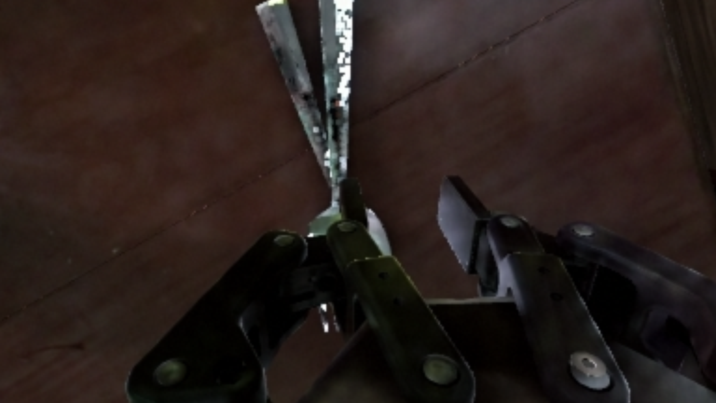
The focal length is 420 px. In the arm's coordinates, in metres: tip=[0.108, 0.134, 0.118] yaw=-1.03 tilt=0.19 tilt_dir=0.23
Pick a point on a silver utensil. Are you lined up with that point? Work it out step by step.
Silver utensil: at (288, 62)
Going straight down, the gripper lands at: (370, 169)
Error right in the picture ≈ -0.041 m
Error up in the picture ≈ 0.055 m
Picture right, in the arm's axes = (cos(yaw), sin(yaw)) = (cos(-1.03), sin(-1.03)) = (0.515, -0.857)
Picture up, in the arm's axes = (-sin(yaw), cos(yaw)) = (0.857, 0.515)
Move = error right · picture right + error up · picture up = -0.041 · (0.515, -0.857) + 0.055 · (0.857, 0.515) = (0.026, 0.063) m
Target = tip + move = (0.108, 0.134) + (0.026, 0.063) = (0.134, 0.197) m
Distance to move = √(0.026² + 0.063²) = 0.068 m
Lined up (within 0.02 m)? 0.068 ≥ 0.02, so no
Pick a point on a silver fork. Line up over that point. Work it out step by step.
Silver fork: at (340, 8)
Going straight down, the gripper lands at: (370, 169)
Error right in the picture ≈ -0.015 m
Error up in the picture ≈ 0.079 m
Picture right, in the arm's axes = (cos(yaw), sin(yaw)) = (cos(-1.03), sin(-1.03)) = (0.515, -0.857)
Picture up, in the arm's axes = (-sin(yaw), cos(yaw)) = (0.857, 0.515)
Move = error right · picture right + error up · picture up = -0.015 · (0.515, -0.857) + 0.079 · (0.857, 0.515) = (0.060, 0.054) m
Target = tip + move = (0.108, 0.134) + (0.060, 0.054) = (0.168, 0.188) m
Distance to move = √(0.060² + 0.054²) = 0.081 m
Lined up to begin with (within 0.02 m)? 0.081 ≥ 0.02, so no
